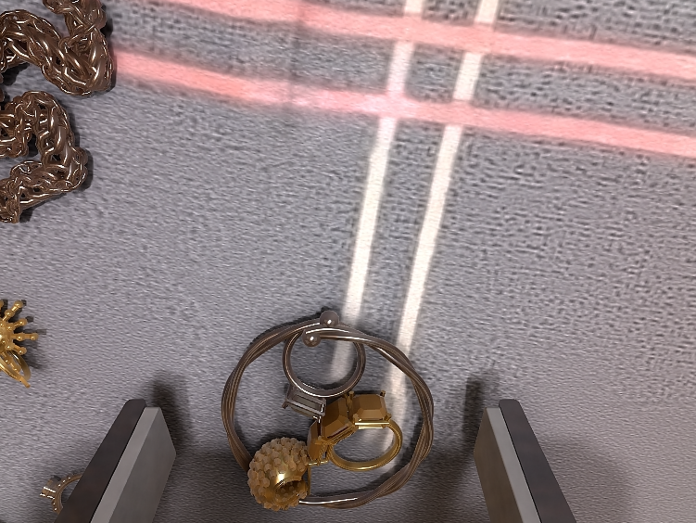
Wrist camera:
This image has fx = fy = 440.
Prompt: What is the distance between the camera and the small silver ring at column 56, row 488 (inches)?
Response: Approximately 5in

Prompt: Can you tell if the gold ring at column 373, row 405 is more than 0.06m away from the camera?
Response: Yes

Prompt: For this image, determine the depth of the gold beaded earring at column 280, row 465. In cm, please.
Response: Approximately 10cm

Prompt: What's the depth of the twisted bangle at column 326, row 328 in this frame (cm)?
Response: Approximately 10cm

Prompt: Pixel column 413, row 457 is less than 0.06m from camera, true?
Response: No

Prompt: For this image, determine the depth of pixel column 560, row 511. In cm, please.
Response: Approximately 8cm

